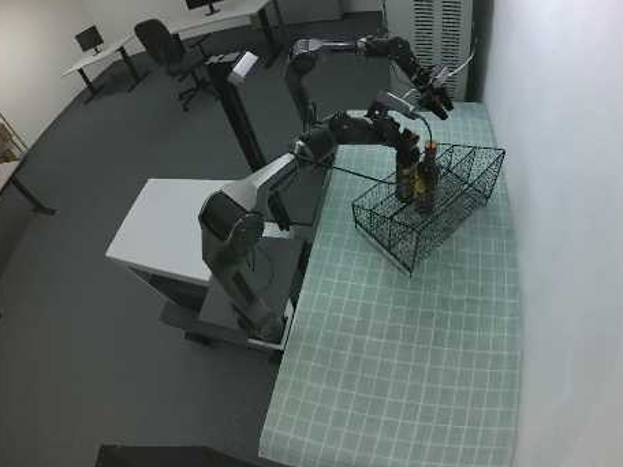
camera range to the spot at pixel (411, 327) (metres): 0.733
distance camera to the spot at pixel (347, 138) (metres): 0.545
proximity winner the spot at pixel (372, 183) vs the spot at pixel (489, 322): spot at pixel (489, 322)
